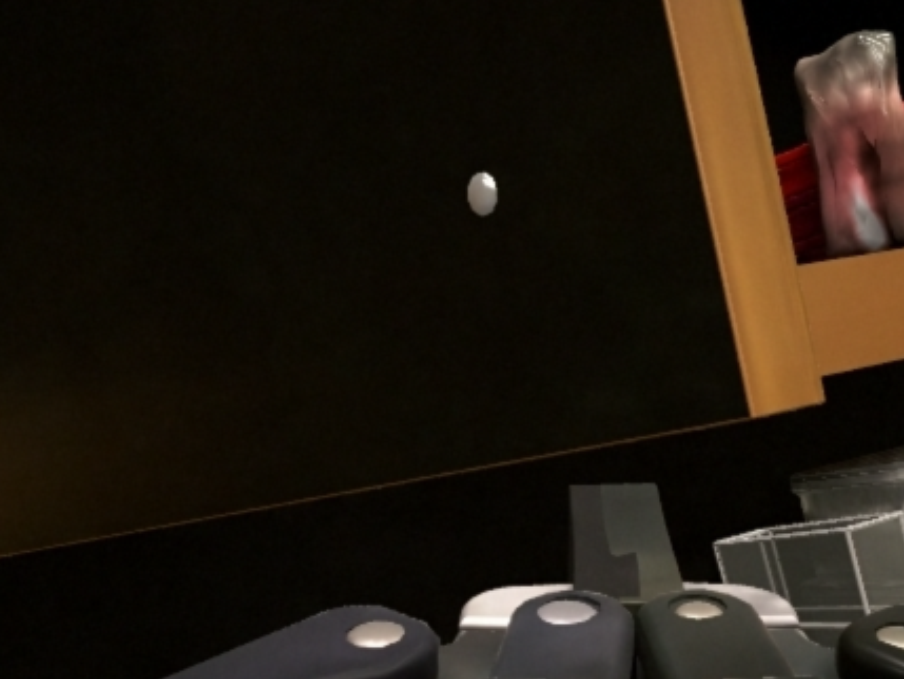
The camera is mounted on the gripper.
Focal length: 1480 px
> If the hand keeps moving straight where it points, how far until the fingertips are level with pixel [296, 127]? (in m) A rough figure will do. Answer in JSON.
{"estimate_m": 0.13}
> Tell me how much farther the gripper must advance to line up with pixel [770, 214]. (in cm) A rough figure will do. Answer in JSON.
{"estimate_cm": 6}
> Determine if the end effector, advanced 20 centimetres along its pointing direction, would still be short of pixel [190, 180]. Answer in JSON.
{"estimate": false}
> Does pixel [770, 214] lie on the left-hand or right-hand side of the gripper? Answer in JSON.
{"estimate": "right"}
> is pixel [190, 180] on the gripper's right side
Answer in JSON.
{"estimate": false}
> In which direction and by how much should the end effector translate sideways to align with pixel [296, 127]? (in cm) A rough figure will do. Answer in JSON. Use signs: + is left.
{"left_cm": 6}
